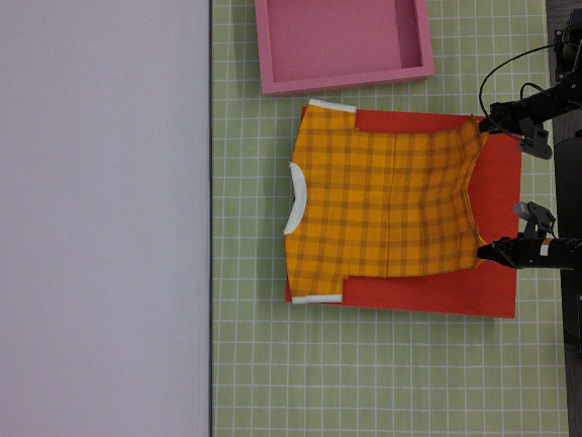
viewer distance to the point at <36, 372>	1.20 meters.
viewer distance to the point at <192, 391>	2.13 meters.
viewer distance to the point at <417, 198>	2.25 meters.
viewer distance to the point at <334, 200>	2.29 meters.
